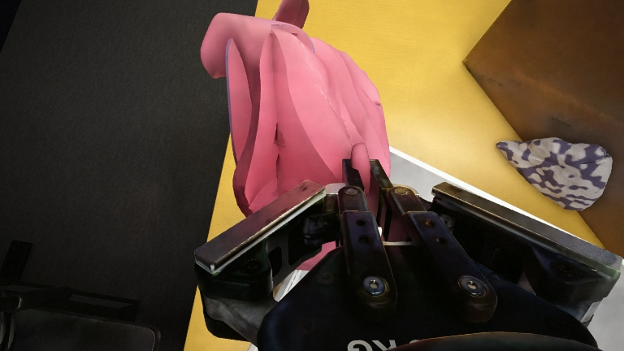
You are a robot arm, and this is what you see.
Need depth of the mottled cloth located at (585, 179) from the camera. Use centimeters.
I'd estimate 41.3 centimeters.

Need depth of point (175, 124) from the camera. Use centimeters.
I'd estimate 130.3 centimeters.

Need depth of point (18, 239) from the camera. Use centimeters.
I'd estimate 117.8 centimeters.

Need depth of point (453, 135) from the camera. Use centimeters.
I'd estimate 51.3 centimeters.

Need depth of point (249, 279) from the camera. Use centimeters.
I'd estimate 8.3 centimeters.

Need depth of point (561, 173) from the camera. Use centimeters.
I'd estimate 43.2 centimeters.

